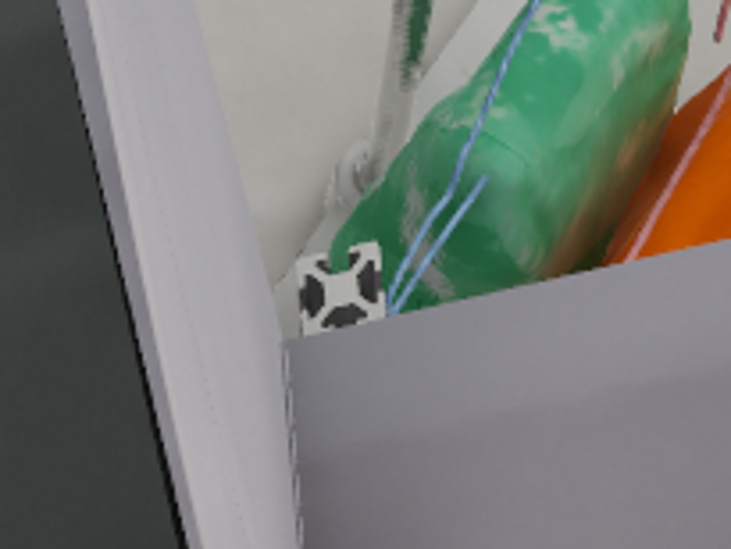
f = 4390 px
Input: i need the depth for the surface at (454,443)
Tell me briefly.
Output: The surface at (454,443) sits 5.3 feet from the camera.
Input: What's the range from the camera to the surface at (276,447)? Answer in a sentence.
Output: Measured from the camera, the surface at (276,447) is 5.5 feet away.
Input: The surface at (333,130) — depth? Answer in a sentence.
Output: In camera coordinates, the surface at (333,130) has a depth of 8.6 feet.
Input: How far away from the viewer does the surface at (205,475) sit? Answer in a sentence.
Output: From the viewpoint of this photo, the surface at (205,475) is 7.4 feet away.
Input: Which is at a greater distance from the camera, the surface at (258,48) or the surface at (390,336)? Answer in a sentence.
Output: In terms of distance to the camera, between the surface at (258,48) and the surface at (390,336) the larger belongs to the surface at (258,48).
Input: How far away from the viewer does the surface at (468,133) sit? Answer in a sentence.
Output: From the lens, the surface at (468,133) is about 7.5 feet away.
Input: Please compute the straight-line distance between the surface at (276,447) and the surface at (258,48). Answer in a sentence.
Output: Measured in 3D, the distance from the surface at (276,447) to the surface at (258,48) is 3.3 feet.
